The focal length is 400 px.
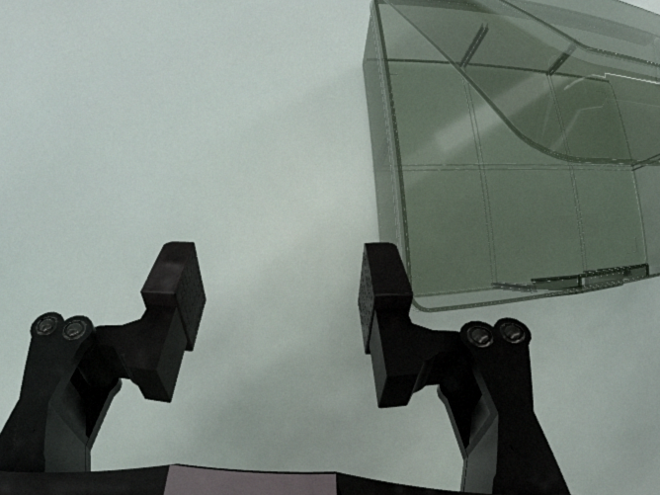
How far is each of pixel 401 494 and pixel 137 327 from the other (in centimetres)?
5.4

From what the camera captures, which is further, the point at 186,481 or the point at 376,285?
the point at 376,285

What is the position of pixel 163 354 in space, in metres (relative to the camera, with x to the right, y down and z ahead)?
(-0.029, 0.020, 0.066)

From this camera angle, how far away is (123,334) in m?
0.07

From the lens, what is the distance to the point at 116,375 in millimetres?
70

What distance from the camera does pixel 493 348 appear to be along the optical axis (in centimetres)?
6.4

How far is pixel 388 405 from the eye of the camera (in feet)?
0.23

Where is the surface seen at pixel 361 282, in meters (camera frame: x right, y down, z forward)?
(0.007, 0.008, 0.093)

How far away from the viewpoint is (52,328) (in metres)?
0.06

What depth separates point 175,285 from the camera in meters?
0.07

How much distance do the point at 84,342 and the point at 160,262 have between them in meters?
0.03

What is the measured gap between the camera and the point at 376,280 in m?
0.08

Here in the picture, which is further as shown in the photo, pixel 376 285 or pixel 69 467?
pixel 376 285

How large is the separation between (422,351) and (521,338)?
18mm

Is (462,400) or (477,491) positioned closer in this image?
(477,491)

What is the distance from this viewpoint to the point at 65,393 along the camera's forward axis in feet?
0.19
